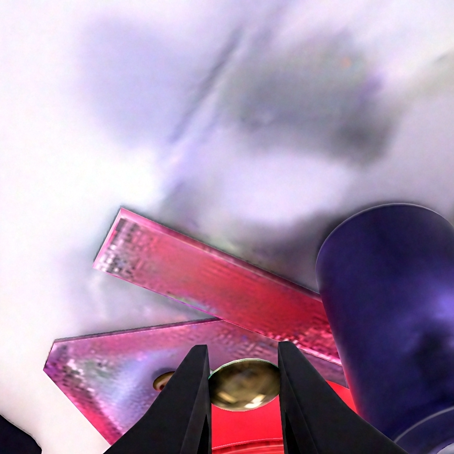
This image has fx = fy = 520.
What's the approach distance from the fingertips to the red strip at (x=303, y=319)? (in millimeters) 94 mm
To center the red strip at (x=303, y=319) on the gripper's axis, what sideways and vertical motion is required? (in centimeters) Right 3.0 cm / down 6.0 cm
